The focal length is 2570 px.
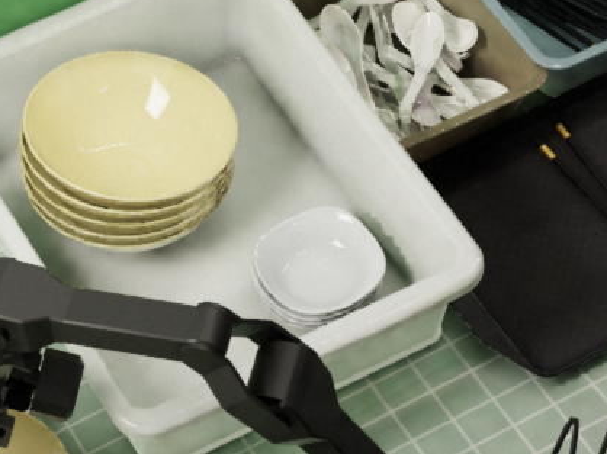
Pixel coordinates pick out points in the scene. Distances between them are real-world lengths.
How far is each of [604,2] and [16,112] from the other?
2.185ft

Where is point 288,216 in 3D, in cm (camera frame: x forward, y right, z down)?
(272.1, -1.6, -1.1)

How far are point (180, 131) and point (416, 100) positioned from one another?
0.257m

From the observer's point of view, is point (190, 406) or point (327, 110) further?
point (327, 110)

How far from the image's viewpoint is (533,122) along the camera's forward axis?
2.791 metres

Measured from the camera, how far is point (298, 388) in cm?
218.9

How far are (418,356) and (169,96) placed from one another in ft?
1.260

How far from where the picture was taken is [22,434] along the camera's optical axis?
2.498 m

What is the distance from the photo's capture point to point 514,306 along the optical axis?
2647mm

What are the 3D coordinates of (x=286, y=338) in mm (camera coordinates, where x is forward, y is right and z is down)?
(2219, -14, 97)

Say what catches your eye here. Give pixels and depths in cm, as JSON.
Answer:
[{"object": "black chopstick", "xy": [593, 197], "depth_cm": 272.1}, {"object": "blue box", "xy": [561, 55], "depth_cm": 284.9}]

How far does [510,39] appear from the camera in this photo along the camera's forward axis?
9.040ft

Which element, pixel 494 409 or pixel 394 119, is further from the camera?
pixel 394 119

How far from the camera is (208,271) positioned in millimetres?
2681

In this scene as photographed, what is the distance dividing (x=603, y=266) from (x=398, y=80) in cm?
30.6

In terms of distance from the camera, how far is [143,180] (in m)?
2.673

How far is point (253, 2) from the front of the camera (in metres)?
2.767

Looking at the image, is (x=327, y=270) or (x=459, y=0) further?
(x=459, y=0)
